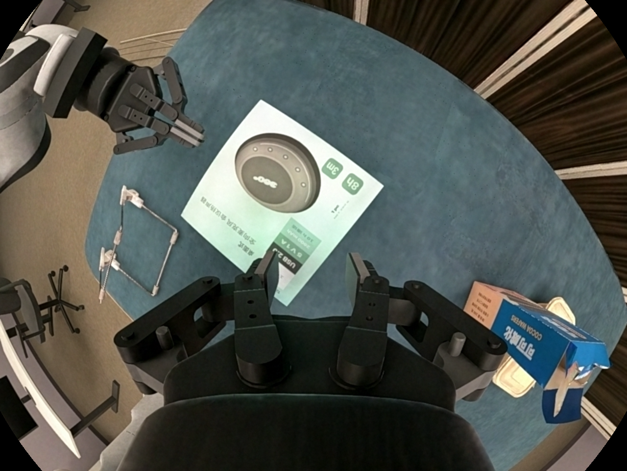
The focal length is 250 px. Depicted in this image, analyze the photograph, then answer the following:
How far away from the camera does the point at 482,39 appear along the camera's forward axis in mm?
383

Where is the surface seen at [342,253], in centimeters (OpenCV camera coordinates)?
(4.0, 2.5, 34.1)

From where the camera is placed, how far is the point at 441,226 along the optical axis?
1.053 ft

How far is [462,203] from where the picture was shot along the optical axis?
314 millimetres

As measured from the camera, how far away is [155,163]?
36.3cm

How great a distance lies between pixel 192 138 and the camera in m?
0.226

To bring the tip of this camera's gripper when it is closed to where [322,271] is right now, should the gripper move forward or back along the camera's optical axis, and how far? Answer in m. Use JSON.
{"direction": "forward", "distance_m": 0.194}

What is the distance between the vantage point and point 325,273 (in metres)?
0.347

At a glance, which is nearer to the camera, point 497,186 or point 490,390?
point 497,186

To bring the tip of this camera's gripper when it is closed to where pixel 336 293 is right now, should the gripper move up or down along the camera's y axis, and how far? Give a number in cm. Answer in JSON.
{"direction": "down", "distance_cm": 6.2}

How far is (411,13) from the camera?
443mm

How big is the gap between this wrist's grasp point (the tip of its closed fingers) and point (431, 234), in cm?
24.0

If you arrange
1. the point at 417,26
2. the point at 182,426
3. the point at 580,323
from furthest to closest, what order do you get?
the point at 417,26
the point at 580,323
the point at 182,426

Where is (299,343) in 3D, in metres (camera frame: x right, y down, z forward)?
(-0.004, 0.033, 0.072)

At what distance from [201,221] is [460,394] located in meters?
0.274

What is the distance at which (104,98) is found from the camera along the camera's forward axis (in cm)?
16.6

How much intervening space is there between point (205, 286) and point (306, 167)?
17.0 centimetres

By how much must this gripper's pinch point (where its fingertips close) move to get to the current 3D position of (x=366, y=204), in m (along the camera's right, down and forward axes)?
(0.052, -0.051, 0.083)

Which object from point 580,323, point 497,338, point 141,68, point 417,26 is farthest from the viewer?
point 417,26

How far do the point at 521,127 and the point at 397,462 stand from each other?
0.967 metres

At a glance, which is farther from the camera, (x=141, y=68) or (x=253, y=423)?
(x=141, y=68)

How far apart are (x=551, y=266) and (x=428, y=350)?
44.0 cm

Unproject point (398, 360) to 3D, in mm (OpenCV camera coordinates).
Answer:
(25, 36, 63)

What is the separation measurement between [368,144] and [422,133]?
3.28 inches

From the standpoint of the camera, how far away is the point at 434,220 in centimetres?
32.1

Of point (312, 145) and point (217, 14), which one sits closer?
point (312, 145)

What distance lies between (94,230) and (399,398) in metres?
0.618
